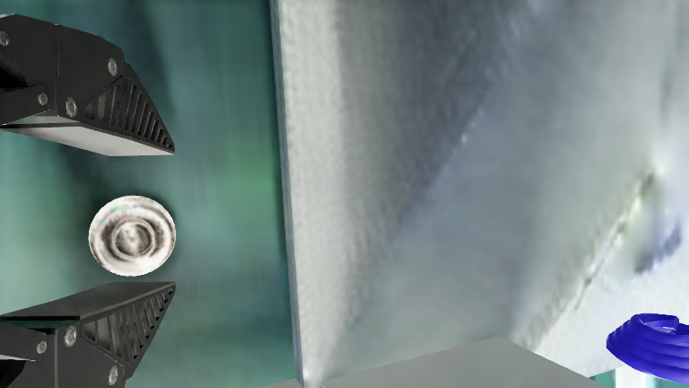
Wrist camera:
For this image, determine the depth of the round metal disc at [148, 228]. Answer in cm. ~21.5 centimetres
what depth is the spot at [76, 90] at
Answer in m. ~0.134 metres
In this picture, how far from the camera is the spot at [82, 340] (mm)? ~134 millimetres
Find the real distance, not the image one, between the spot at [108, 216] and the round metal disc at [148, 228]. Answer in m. ~0.017 metres
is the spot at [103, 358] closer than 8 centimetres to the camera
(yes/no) no
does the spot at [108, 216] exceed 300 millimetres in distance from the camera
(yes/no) no
